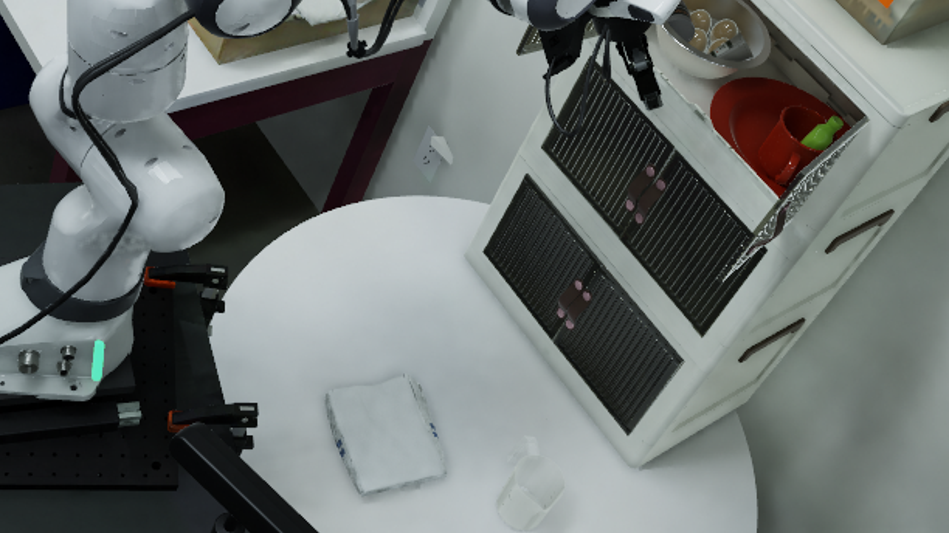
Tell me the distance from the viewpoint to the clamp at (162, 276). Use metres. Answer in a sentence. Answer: The camera is 1.8m from the clamp at (162, 276).
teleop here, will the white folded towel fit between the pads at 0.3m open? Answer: yes
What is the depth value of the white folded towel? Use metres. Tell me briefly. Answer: About 2.1m from the camera.
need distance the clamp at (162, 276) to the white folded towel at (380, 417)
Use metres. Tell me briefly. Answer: Estimated: 0.4m.
